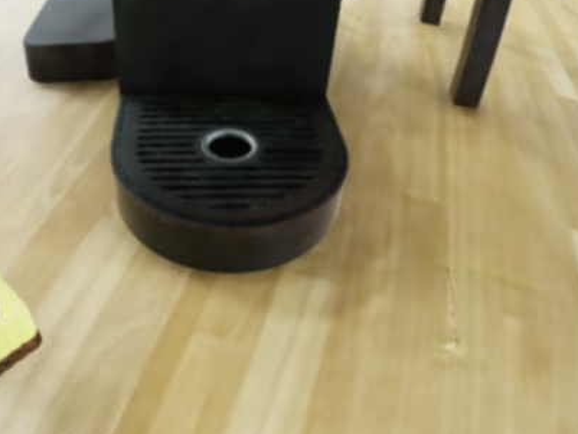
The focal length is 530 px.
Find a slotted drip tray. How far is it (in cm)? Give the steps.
Pixel: (152, 156)
Opposite edges: (118, 160), (340, 160)
Size in pixels = 340 - 118 = 222 px
Physical size ≈ 10.8 cm
Depth = focal length × physical size / size in pixels = 530 × 10.8 / 222 = 25.8 cm
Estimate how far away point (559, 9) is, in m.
0.604
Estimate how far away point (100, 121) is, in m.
0.325
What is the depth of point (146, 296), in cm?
23.0
